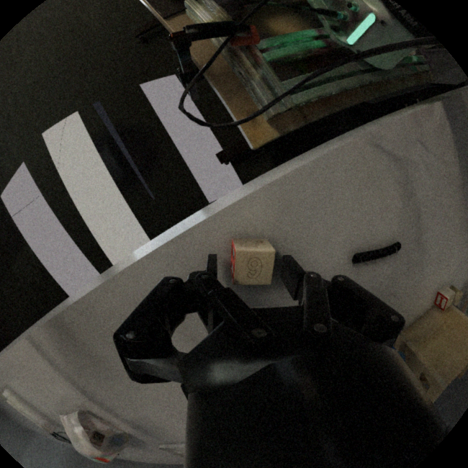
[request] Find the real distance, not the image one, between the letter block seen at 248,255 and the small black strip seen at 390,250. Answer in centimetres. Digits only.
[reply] 17.1
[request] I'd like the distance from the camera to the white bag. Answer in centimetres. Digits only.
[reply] 28.8
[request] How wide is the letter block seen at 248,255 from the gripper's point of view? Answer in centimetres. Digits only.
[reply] 3.4
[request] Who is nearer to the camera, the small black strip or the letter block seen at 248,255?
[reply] letter block
